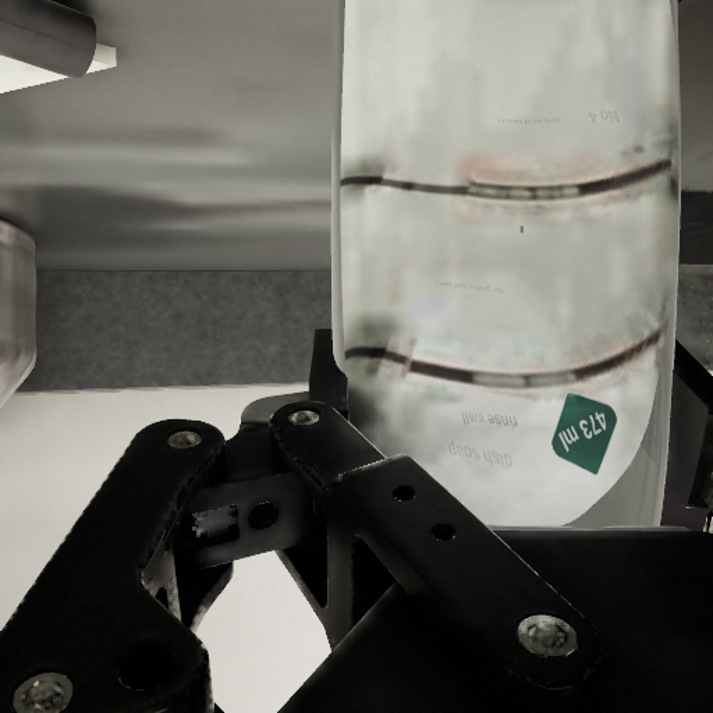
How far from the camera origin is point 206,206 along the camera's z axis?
1.633ft

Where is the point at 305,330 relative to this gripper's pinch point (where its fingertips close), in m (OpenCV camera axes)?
(-0.073, -0.023, 0.483)

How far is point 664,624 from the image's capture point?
8.5 cm

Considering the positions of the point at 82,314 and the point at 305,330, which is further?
the point at 305,330

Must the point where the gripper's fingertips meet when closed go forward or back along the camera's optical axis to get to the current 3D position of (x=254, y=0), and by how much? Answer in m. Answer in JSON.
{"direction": "forward", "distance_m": 0.111}

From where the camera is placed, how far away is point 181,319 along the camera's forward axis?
0.633m

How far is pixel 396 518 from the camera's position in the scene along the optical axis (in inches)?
3.65

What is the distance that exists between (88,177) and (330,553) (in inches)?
15.25

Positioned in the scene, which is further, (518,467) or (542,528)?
(518,467)

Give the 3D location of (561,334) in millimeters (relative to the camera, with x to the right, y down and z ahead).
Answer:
(38, -4, 139)

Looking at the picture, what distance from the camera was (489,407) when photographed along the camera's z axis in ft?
0.458

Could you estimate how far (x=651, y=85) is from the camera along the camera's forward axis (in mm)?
140

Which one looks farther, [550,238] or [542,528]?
[550,238]

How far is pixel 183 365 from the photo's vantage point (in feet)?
2.059

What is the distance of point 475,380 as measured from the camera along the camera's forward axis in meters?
0.139

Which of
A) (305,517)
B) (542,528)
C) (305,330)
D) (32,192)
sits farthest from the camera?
(305,330)

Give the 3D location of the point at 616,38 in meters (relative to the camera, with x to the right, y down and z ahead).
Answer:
(0.048, -0.058, 0.139)

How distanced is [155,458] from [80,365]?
1.745 feet

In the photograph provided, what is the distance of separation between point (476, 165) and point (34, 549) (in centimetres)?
57.0

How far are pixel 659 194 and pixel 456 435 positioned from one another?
5.9 cm

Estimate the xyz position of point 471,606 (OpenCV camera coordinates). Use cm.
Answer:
(1.2, 2.6, 7.9)

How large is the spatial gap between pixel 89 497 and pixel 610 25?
572 millimetres

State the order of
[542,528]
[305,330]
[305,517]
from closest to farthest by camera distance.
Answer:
[542,528]
[305,517]
[305,330]

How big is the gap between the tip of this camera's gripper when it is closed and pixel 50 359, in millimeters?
507

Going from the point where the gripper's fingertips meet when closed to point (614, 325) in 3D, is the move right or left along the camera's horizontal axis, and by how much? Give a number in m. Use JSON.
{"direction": "right", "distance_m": 0.019}

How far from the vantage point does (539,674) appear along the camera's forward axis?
0.235 feet

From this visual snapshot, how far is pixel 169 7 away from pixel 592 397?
23.3 centimetres
